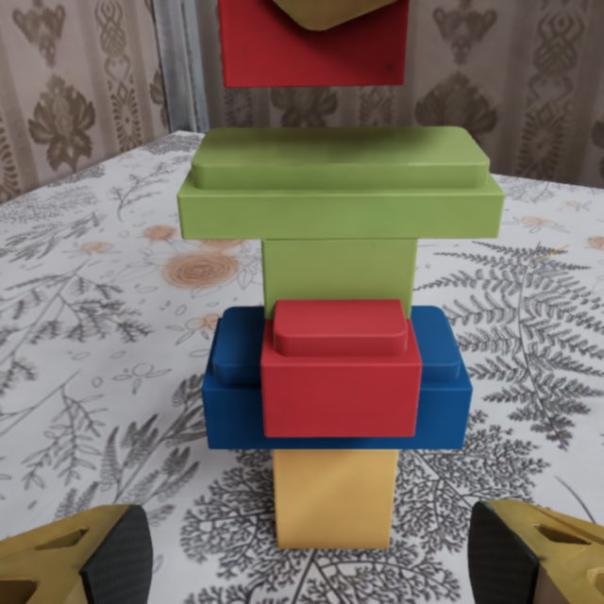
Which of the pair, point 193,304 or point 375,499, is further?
point 193,304

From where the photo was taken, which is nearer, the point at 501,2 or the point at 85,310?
the point at 85,310

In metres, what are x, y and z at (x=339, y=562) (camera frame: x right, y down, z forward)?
(0.010, 0.072, 0.168)

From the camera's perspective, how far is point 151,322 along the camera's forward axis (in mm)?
274

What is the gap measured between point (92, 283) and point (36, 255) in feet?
0.170

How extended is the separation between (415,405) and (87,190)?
0.355m

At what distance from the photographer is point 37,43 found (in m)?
0.449

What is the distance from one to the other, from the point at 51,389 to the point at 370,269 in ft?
0.525

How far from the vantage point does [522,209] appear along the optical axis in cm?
38.2

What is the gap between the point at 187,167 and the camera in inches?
18.02

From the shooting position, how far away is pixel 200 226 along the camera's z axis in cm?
12.1

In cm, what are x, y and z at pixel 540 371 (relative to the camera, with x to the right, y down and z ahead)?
(9.4, 2.7, 24.1)

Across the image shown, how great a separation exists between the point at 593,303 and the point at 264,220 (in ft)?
0.714

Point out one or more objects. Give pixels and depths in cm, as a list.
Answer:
- small orange toy brick (332, 486): 15.9 cm
- long red toy brick (342, 377): 12.0 cm

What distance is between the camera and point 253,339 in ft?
0.496

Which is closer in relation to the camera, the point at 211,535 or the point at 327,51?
the point at 327,51

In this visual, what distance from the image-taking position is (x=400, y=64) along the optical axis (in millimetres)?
105

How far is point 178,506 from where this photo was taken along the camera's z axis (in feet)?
0.609
